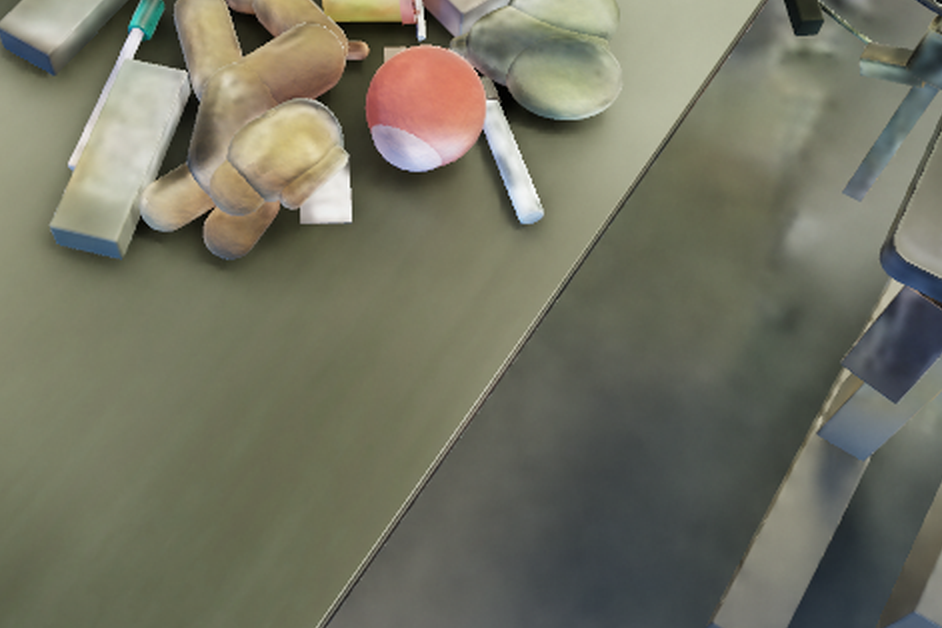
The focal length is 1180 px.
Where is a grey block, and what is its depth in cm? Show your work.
Location: (145, 139)
Edge pixels: (86, 143), (157, 172)
Size in pixels = sqrt((157 - 86)^2 + (172 - 143)^2) = 77 px
Actual size: about 4.6 cm
Depth = focal length * actual size / size in pixels = 1180 * 4.6 / 77 = 70.5 cm
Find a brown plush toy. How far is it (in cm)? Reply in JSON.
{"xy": [279, 143], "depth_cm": 66.7}
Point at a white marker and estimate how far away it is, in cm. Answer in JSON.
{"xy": [517, 187], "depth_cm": 72.2}
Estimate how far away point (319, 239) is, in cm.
72.0
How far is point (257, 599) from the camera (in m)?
0.616
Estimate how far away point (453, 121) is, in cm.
69.2
